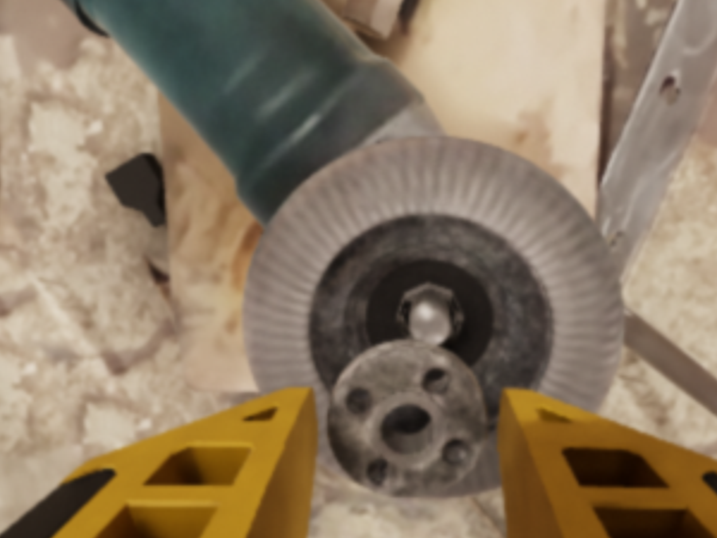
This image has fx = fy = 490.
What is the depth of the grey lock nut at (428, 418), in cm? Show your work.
True span: about 3.0 cm
Edge pixels: (327, 418), (487, 418)
Span in pixels = 487 - 327 = 160 px
Distance = focal length * true span / span in pixels = 490 * 3.0 / 160 = 9.2 cm
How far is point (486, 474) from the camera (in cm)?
12.3
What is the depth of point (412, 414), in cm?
12.5
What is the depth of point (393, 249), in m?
0.12
